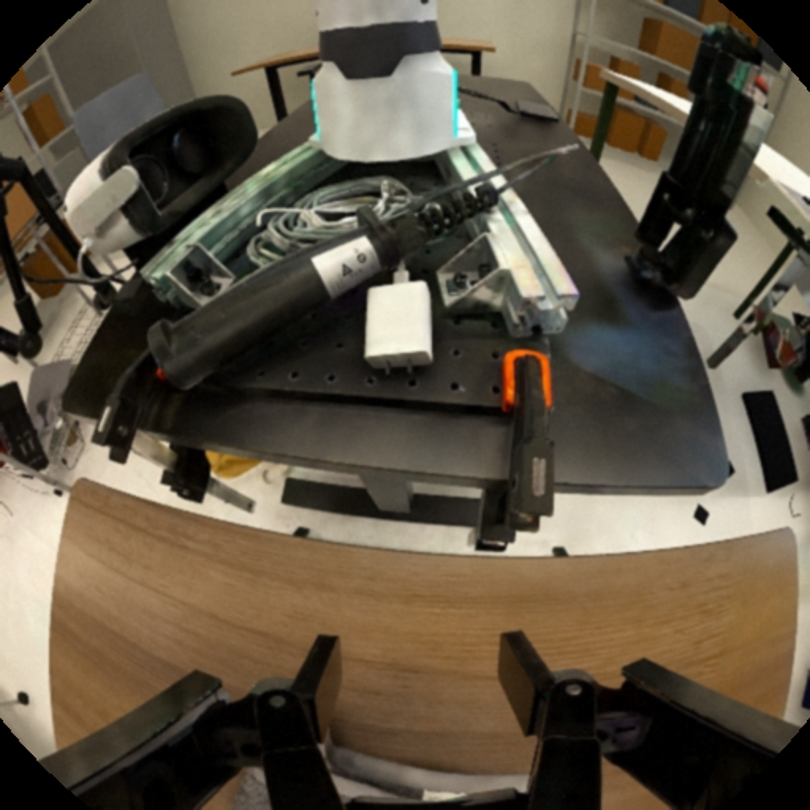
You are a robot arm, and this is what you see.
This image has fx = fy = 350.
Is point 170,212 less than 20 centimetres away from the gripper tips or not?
no
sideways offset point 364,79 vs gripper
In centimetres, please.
left by 4.0 centimetres
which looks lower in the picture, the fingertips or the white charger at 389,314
the fingertips
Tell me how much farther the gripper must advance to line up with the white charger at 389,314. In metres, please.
approximately 0.075 metres
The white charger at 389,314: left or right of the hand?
left
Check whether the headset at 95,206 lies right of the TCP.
no
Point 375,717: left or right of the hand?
left
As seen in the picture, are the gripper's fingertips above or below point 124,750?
above
